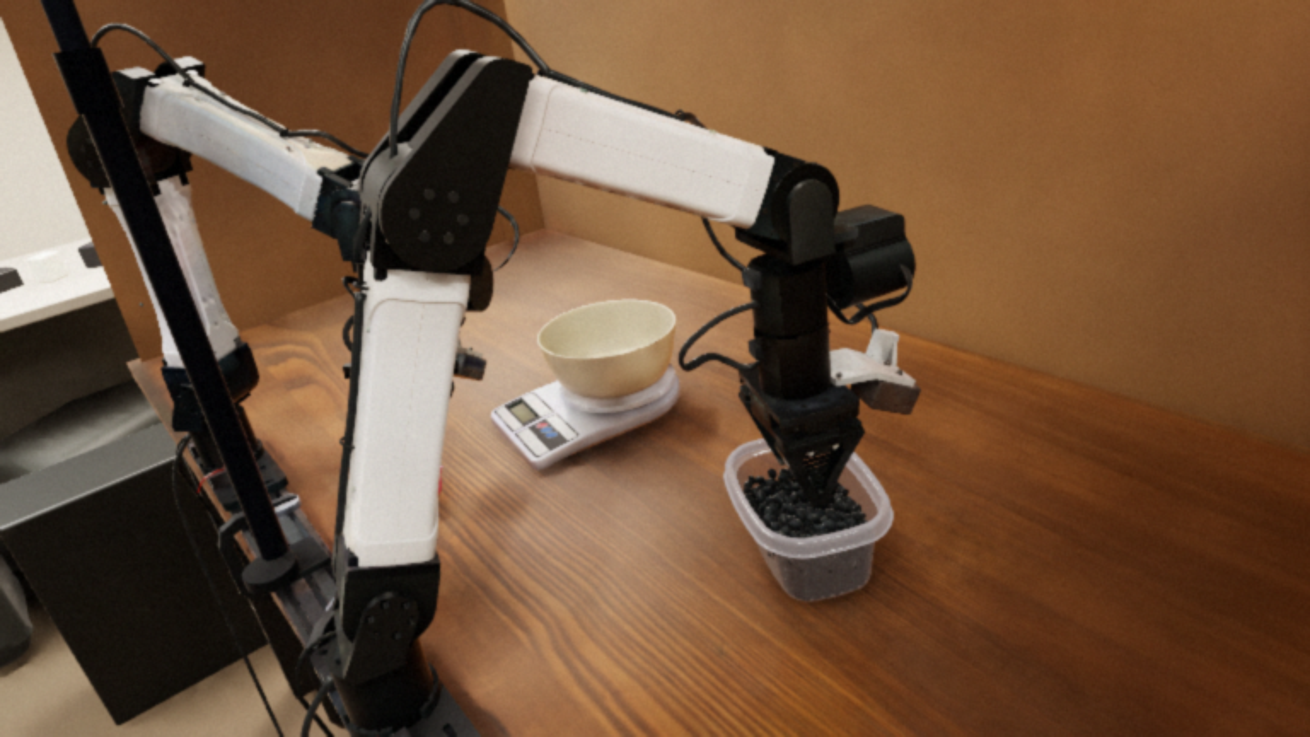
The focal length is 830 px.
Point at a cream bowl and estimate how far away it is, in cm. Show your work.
Position in the image: (597, 347)
Edges: (541, 349), (673, 349)
Size in pixels = 673 - 541 = 132 px
Actual size ≈ 16.3 cm
Depth = focal length × actual size / size in pixels = 830 × 16.3 / 132 = 102.5 cm
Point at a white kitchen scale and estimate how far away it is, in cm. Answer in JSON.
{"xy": [556, 420], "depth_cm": 97.8}
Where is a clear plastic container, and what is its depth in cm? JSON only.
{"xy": [754, 459], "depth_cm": 77.9}
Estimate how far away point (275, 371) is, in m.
1.29
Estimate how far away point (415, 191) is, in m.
0.45
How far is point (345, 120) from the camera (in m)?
1.49
